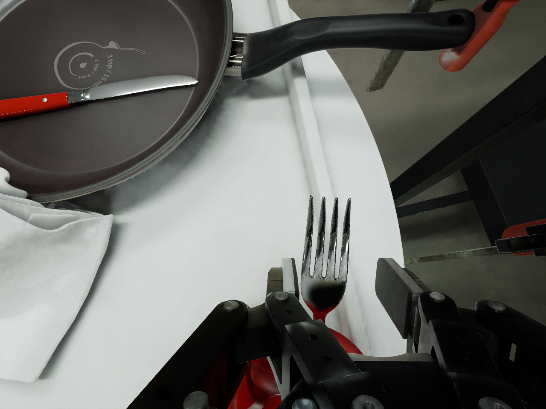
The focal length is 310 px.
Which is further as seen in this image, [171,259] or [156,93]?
[156,93]

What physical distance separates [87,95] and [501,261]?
3.884ft

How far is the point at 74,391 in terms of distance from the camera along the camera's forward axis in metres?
0.253

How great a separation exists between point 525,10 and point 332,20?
1500 mm

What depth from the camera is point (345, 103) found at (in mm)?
321

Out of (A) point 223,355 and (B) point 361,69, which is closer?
(A) point 223,355

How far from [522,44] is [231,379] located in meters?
1.601

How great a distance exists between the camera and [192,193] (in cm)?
29.2

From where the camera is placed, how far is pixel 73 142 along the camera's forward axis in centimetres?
30.0

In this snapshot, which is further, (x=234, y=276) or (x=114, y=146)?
(x=114, y=146)

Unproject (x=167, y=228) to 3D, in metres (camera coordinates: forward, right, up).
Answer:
(0.284, -0.096, -0.021)

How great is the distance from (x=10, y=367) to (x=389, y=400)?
28.7 centimetres

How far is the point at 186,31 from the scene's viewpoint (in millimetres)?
331

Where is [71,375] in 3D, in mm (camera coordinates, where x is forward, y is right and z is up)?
(256, -164, -140)

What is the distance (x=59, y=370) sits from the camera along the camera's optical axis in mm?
257

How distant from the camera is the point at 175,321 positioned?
0.266m

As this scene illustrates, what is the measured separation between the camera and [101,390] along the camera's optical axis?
25.3 centimetres
